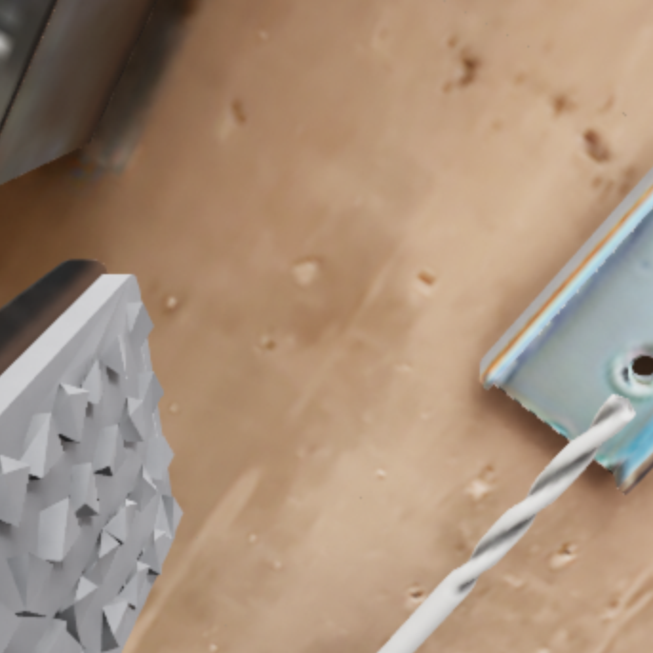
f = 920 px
Input: As seen in the photo, which lies farther from the camera: the spot at pixel (x=375, y=629) or the spot at pixel (x=482, y=356)?
Output: the spot at pixel (x=375, y=629)
Input: What distance is the spot at pixel (x=516, y=286) from the camera at? In cm, please.
Output: 17.9 cm
Input: Please verify whether the lens is less than 24 cm from the spot at pixel (x=90, y=235). Write 1 for yes and 0 for no.
Output: 1
Input: Camera-to-spot at pixel (x=619, y=391) range? In cm, please.
Output: 17.9 cm
Input: What distance is the spot at pixel (x=149, y=646) from the camera at? In cm, please.
Output: 23.0 cm
Input: The spot at pixel (x=516, y=286) from the spot at pixel (x=423, y=404), distance? In cm, please.
Output: 3.2 cm
Input: How much distance separates the camera from the spot at pixel (x=423, y=404)? In cm, please.
Output: 19.2 cm
